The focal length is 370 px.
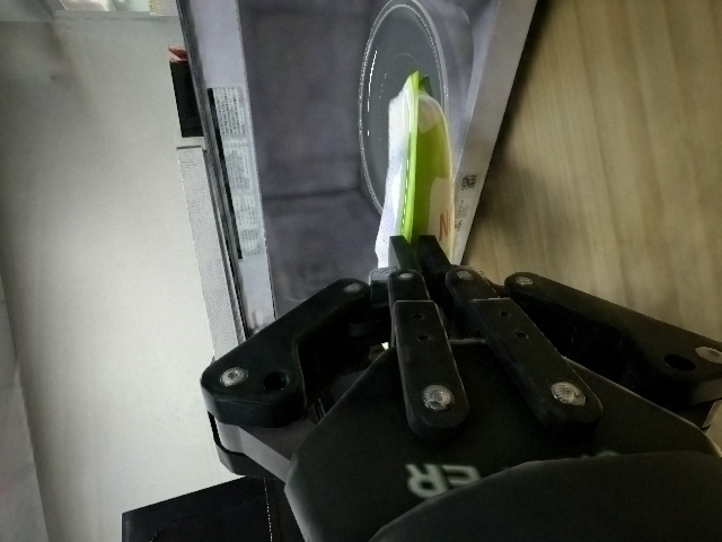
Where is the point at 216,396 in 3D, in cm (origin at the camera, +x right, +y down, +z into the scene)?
(-3.1, 2.7, 8.0)

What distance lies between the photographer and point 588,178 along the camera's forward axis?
0.27 m

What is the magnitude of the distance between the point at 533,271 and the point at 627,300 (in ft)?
0.29

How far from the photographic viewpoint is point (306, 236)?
0.52m

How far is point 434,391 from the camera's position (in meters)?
0.07

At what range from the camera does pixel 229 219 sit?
0.29 m

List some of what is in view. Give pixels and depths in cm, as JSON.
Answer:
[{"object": "light grey strip", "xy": [222, 314], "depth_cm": 73.4}]

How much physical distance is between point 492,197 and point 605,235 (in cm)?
12.8

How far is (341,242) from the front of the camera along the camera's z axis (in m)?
0.52

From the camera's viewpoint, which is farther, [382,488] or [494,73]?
[494,73]

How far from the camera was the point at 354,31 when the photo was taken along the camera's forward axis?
1.595 feet

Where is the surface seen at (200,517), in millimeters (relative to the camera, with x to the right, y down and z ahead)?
(-294, 452, 684)

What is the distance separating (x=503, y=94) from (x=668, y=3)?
0.361ft

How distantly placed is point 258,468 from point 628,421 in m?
0.08

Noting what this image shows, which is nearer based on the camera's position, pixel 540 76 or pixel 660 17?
pixel 660 17

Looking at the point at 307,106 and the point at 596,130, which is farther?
the point at 307,106

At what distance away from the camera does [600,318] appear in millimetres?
103

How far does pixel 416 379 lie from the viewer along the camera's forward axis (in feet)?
0.25
